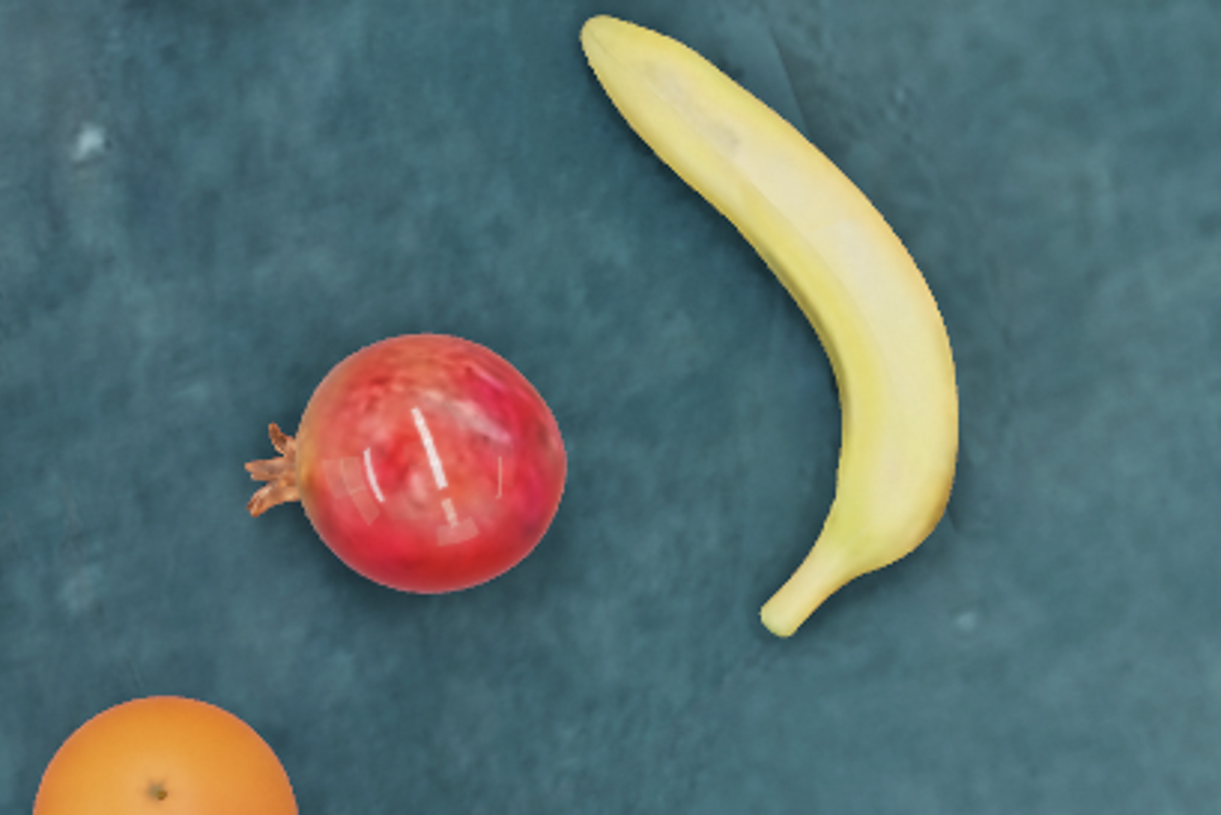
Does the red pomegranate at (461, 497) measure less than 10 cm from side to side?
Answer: yes
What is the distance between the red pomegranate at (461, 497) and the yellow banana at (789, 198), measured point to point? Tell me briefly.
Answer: Best guess: 15 cm.
